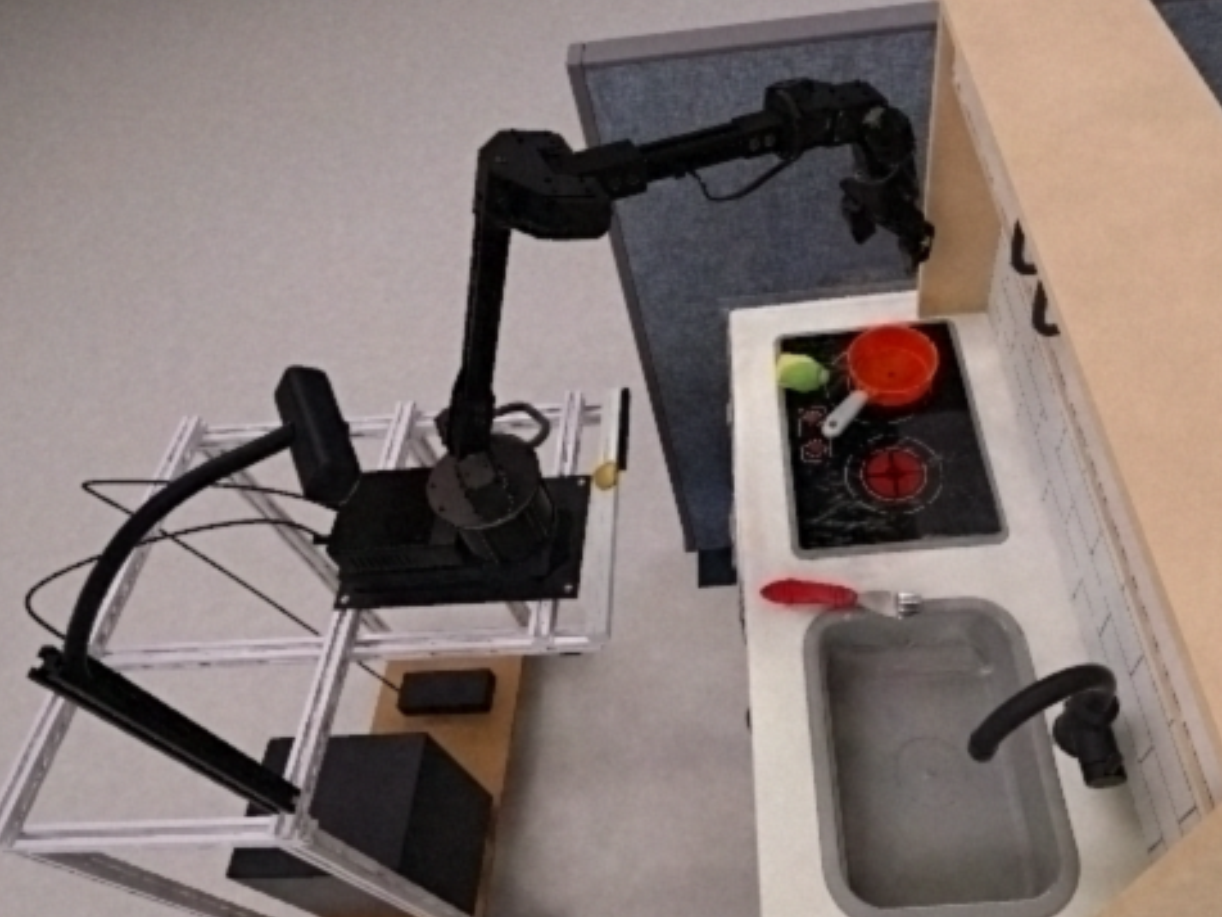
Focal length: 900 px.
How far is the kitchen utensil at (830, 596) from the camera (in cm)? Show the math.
Real size ≈ 13.6 cm
Endpoints: (760, 588), (918, 607)
Apparent size = √((918 − 760)² + (607 − 588)²) = 159 px
Distance from the camera = focal length × real size ÷ apparent size = 900 × 13.6 ÷ 159 = 77.0 cm
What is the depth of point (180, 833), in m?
0.769
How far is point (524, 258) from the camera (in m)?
2.171
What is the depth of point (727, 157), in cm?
66.8
